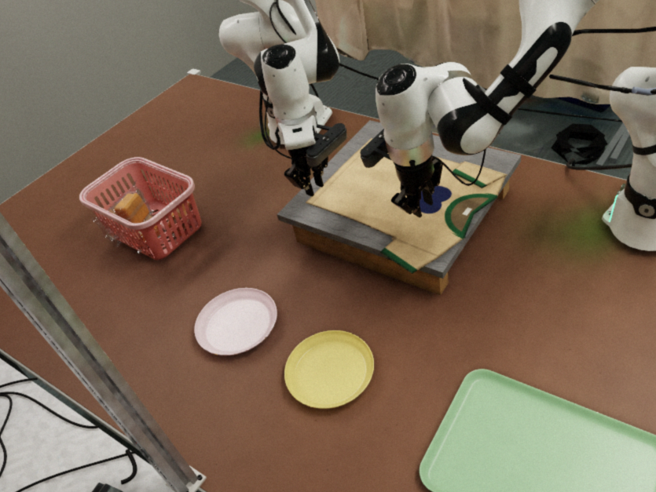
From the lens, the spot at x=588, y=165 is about 2.68 m away.
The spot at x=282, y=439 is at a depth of 1.14 m.
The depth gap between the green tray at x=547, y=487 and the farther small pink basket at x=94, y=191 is 0.63 m.
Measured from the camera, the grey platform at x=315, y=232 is 1.41 m away.
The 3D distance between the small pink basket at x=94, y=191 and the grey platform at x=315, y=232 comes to 0.64 m.
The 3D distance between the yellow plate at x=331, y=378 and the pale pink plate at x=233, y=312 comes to 0.31 m.
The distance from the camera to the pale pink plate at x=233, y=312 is 1.39 m.
